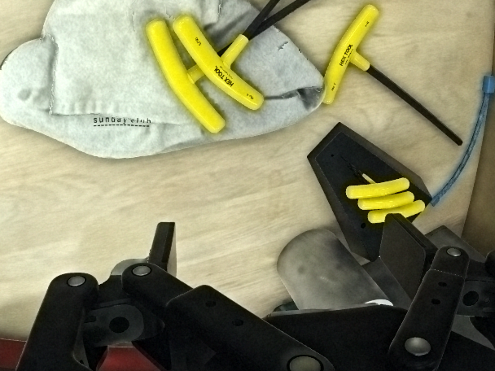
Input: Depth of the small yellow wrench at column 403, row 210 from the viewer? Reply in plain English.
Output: It's 38.3 centimetres away.
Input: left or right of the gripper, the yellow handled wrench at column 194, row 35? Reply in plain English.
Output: Pretty sure it's left.
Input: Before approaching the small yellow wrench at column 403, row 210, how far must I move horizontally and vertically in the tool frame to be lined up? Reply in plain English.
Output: Move 18.9 centimetres right and 8.0 centimetres down.
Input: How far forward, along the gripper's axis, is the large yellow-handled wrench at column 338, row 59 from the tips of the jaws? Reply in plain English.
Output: Roughly 27.8 centimetres ahead of the tips.
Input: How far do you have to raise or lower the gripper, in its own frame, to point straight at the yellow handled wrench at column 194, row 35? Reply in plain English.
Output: It's 8.8 centimetres up in the gripper's frame.
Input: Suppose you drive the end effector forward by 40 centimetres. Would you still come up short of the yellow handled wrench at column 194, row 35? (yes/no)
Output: no
